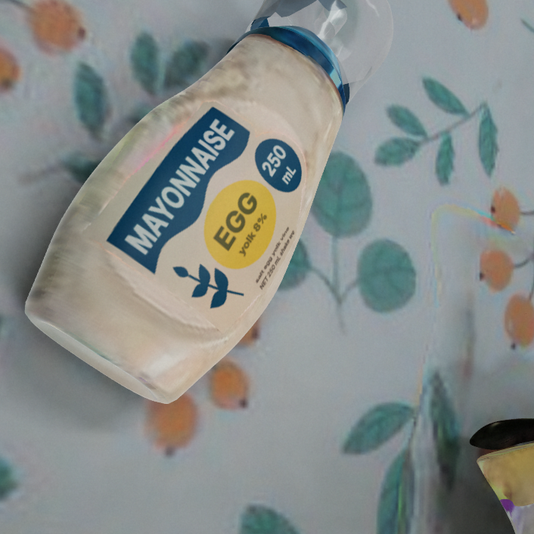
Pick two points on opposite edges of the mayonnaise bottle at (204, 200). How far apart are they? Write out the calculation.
Physical size ≈ 6.6 cm
Opposite edges: (118, 143), (291, 258)
Size in the image = √((291 - 118)² + (258 - 143)²) = 208 px
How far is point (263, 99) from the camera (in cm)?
21.4
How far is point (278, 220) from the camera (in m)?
0.21
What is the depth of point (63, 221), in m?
0.20
